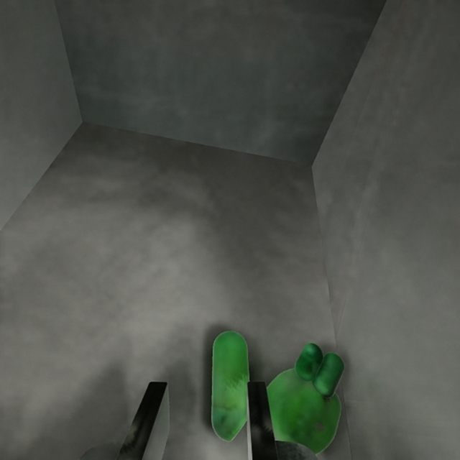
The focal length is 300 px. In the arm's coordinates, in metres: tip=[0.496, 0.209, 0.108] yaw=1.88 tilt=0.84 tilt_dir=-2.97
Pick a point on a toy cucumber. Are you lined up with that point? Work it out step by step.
Toy cucumber: at (230, 366)
Spot straight below the gripper: (197, 423)
Offset right in the picture ~ 0.015 m
Offset up in the picture ~ 0.024 m
Picture right, in the arm's axes = (cos(yaw), sin(yaw)) = (cos(1.88), sin(1.88)) = (-0.304, 0.953)
Picture up, in the arm's axes = (-sin(yaw), cos(yaw)) = (-0.953, -0.304)
Move = offset right * picture right + offset up * picture up = 0.015 * (-0.304, 0.953) + 0.024 * (-0.953, -0.304) = (-0.027, 0.007) m
New position = tip + move = (0.496, 0.209) + (-0.027, 0.007) = (0.469, 0.216) m
Length of the move = sqrt((-0.027)**2 + 0.007**2) = 0.028 m
Lined up (within 0.02 m)? 0.028 >= 0.02, so no
